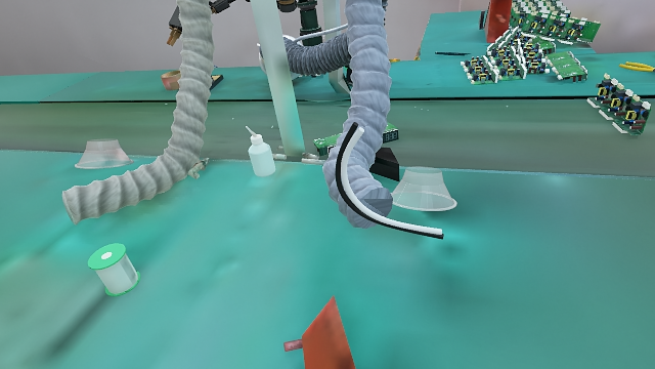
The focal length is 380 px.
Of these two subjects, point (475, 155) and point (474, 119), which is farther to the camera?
point (474, 119)

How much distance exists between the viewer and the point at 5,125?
1.433 metres

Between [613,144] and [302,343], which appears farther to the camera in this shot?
[613,144]

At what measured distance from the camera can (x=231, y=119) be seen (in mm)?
1212

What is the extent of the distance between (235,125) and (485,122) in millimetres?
718

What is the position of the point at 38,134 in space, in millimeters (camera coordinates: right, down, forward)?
(-1001, -172, 1312)

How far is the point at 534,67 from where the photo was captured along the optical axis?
46.70 inches

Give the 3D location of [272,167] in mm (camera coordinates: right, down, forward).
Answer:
(-127, -39, 876)

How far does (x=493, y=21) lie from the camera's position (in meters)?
1.481

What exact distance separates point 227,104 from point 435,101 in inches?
27.64

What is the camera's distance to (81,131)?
50.63 inches

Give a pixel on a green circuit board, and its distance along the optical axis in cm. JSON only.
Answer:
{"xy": [634, 122], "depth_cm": 82.9}

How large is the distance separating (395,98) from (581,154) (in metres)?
0.529

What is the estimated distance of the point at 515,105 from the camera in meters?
1.048

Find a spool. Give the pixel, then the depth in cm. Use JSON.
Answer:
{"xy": [107, 258], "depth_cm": 61.0}

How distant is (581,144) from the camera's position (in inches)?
33.45

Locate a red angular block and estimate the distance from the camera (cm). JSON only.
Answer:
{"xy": [329, 333], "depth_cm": 48.6}

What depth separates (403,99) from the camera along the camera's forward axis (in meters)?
1.166

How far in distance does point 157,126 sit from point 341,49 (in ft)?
2.183

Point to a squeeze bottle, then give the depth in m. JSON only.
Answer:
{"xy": [261, 158], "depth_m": 0.849}
